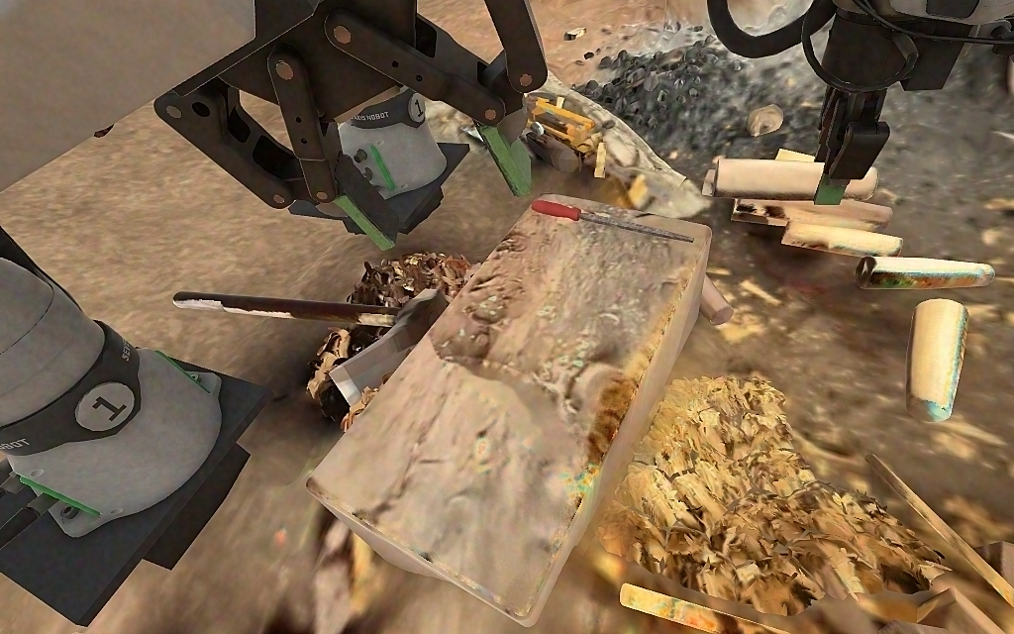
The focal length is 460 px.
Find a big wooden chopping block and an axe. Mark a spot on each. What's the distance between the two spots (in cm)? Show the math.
Big wooden chopping block: pixel (506, 464), depth: about 37.1 cm
Axe: pixel (386, 353), depth: about 57.4 cm
Offset across the image: about 16.5 cm
Depth offset = 57.4 - 37.1 = 20.3 cm
Distance = sqrt(offset across the image^2 + depth offset^2) = sqrt(16.5^2 + 20.3^2) = 26.2 cm
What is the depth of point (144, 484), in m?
0.437
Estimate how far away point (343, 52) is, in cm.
16.3
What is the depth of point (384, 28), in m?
0.158
